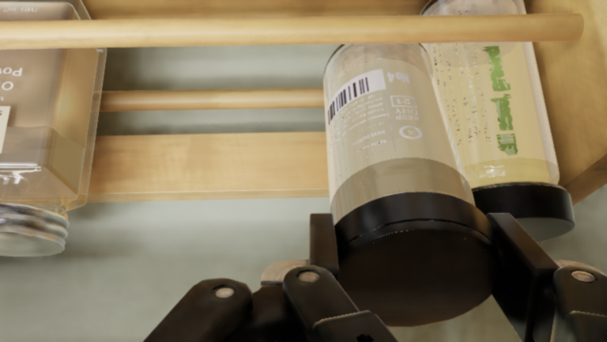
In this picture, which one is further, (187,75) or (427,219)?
(187,75)

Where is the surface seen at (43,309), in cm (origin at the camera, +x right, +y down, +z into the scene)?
(-11.8, 6.3, 24.2)

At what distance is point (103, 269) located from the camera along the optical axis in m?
0.248

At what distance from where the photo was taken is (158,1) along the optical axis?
234 mm

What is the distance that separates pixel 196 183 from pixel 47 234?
70 millimetres

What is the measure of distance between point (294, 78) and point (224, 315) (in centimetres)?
19.5

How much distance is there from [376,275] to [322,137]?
0.118 meters

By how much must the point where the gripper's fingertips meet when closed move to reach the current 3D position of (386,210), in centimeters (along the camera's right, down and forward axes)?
(-1.0, -1.1, -2.5)

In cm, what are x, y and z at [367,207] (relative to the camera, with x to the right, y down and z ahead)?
(1.8, 1.0, 14.7)

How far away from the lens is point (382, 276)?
0.151m

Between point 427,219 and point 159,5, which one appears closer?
point 427,219

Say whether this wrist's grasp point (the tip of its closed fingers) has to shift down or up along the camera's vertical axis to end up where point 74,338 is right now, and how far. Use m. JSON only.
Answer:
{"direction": "down", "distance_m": 0.053}

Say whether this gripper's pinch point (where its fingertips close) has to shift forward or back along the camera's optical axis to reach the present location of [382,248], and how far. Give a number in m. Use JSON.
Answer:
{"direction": "back", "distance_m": 0.026}

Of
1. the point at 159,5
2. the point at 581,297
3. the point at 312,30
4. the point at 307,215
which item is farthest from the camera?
the point at 307,215

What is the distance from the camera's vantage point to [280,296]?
12.1 centimetres

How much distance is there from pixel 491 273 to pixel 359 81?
81mm

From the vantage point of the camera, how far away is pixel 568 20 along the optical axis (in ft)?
0.628

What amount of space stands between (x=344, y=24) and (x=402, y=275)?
92 mm

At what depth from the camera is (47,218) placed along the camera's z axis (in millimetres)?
203

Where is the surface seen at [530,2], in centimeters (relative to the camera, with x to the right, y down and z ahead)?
(10.1, -7.4, 23.6)

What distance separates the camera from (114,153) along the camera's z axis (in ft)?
0.841

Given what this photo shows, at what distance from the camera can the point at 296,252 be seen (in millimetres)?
251

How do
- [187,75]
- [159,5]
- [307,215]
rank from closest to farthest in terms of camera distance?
[159,5] → [307,215] → [187,75]

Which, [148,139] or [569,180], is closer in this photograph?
[569,180]

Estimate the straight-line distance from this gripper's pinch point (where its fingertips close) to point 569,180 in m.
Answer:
0.081

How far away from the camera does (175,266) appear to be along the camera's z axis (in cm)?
24.9

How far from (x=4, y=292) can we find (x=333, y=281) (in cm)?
19.6
